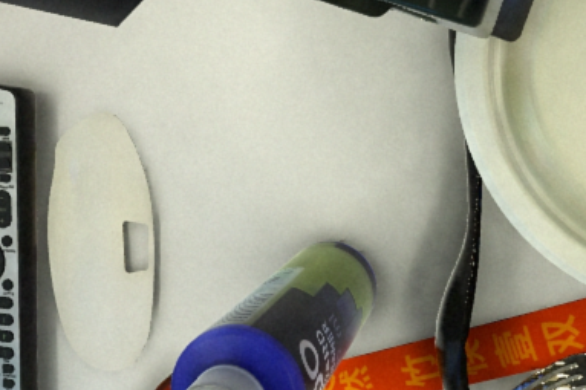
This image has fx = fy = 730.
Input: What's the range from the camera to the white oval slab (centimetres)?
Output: Roughly 42.4 centimetres from the viewpoint.
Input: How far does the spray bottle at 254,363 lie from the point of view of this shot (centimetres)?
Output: Around 25.4 centimetres.
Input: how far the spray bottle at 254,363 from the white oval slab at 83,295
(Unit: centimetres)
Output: Looks like 21.3 centimetres.
